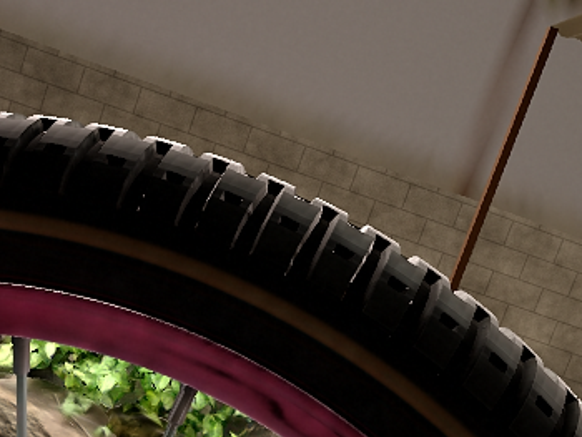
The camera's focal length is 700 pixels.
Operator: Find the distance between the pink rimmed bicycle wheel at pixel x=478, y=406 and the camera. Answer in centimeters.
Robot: That's 14.5 centimeters.
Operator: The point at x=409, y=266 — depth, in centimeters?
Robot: Its depth is about 15.6 centimeters.
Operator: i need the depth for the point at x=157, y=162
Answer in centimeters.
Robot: Around 15.9 centimeters.
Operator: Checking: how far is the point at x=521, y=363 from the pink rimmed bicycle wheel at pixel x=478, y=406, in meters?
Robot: Looks like 0.021 meters.
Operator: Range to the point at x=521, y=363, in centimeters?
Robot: Maybe 16.0 centimeters.
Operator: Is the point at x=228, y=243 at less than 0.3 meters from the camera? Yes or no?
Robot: yes
